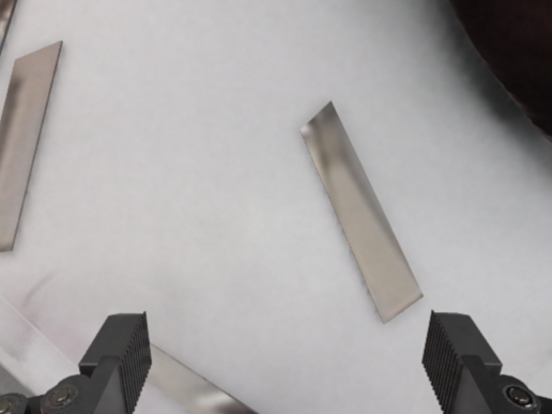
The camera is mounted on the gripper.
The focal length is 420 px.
estimated depth of point (429, 262) = 212 mm.
point (307, 301) depth = 215 mm.
point (236, 334) camera range = 217 mm.
point (402, 284) camera range = 211 mm.
point (401, 251) → point (236, 334) length = 93 mm.
point (402, 284) → point (307, 301) length = 48 mm.
